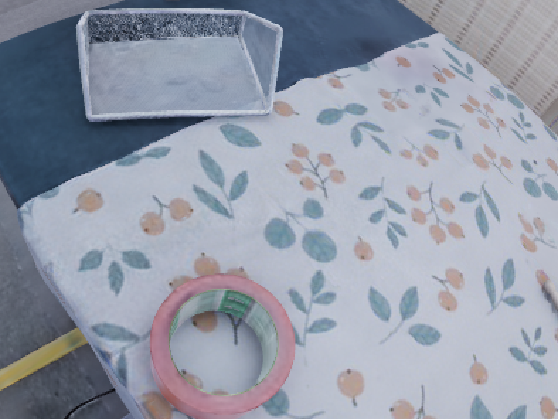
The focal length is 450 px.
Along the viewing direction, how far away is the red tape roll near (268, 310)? That's 0.318 m.
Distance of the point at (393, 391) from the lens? It's 0.352 m away.
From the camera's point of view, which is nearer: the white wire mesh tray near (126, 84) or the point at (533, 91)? The white wire mesh tray near (126, 84), it seems.
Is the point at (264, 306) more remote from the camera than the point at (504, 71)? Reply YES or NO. NO
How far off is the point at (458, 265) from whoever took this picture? The point at (458, 265) sits about 0.444 m away.
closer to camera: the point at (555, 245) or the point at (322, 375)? It's the point at (322, 375).
